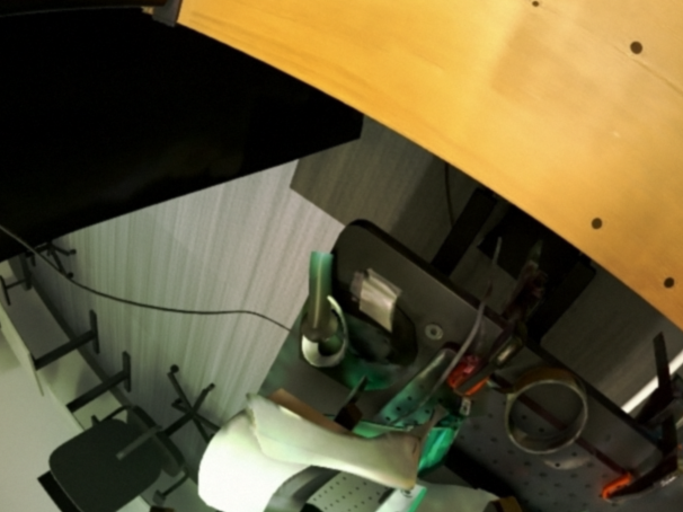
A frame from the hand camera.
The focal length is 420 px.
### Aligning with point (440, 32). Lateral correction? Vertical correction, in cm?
right: 9.3 / up: 15.1

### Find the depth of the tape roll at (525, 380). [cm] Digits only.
32.6

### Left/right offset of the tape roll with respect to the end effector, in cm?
right: 19.1

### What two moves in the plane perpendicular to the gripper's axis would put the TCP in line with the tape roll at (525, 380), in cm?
right: 19.1 / down: 13.3

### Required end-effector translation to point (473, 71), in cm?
right: 11.6 / up: 12.2 / forward: 23.0

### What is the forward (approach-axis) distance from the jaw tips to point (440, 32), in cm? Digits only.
24.4

